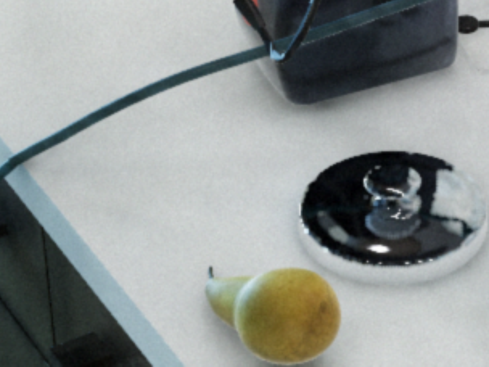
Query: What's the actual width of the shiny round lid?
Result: 0.13 metres
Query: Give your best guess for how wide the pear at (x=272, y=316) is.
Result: 0.06 metres
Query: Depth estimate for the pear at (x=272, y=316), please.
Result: 1.66 metres
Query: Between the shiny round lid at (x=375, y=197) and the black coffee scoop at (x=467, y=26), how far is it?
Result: 0.24 metres
